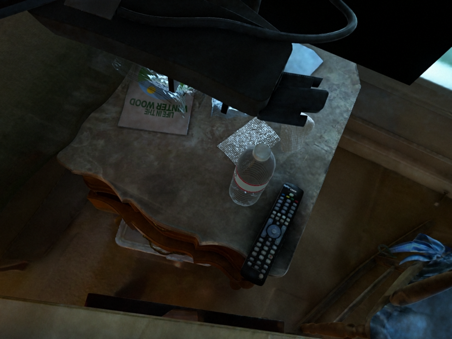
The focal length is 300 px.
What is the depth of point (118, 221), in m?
1.095
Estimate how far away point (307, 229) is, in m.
1.181
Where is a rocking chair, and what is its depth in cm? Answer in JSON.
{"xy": [346, 331], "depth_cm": 79.3}
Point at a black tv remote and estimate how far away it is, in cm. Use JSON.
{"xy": [262, 258], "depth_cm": 56.1}
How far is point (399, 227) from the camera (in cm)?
121.7
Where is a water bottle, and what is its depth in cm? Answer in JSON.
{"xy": [254, 184], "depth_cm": 49.3}
